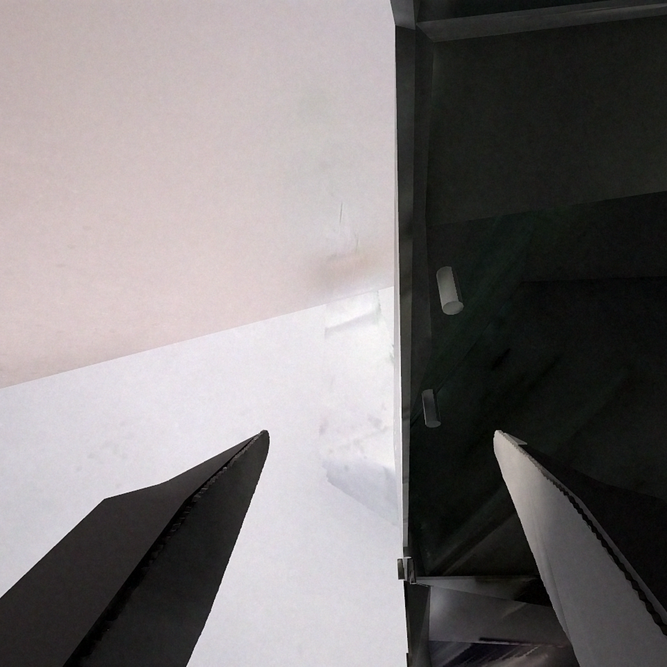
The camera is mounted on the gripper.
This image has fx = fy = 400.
alignment offset from the gripper axis to pixel column 591, row 109 (centimeters) = 10 right, 10 up
pixel column 591, row 109 approach depth from the fingertips (centimeters) = 13
